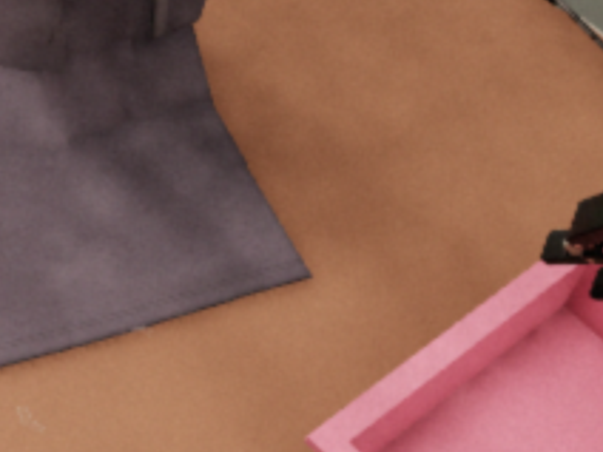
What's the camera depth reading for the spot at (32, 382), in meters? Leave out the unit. 1.41
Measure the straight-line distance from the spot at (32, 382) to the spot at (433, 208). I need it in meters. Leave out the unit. 0.41
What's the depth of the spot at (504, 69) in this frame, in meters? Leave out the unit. 1.77
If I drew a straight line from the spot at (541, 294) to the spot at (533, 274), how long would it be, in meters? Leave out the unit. 0.02
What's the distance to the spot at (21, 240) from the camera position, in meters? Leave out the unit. 1.49
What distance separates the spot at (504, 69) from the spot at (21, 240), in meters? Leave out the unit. 0.53
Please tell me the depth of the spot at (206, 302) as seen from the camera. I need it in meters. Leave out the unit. 1.50
